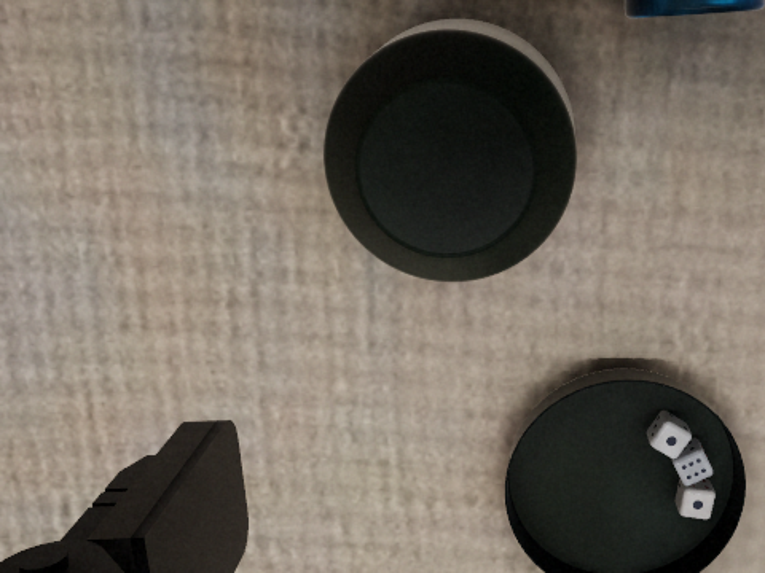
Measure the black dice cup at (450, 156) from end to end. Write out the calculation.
Actual span ~ 7.4 cm
Edge pixels: (450, 19), (450, 281)
Apparent span = 281 - 19 = 262 px
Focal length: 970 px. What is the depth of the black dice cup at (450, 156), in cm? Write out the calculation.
Depth = focal length * actual span / apparent span = 970 * 7.4 / 262 = 27.4 cm
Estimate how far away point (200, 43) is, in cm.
30.8
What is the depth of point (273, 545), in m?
0.357
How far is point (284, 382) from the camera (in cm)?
33.9
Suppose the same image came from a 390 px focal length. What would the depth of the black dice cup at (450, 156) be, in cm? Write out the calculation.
Depth = focal length * actual span / apparent span = 390 * 7.4 / 262 = 11.0 cm
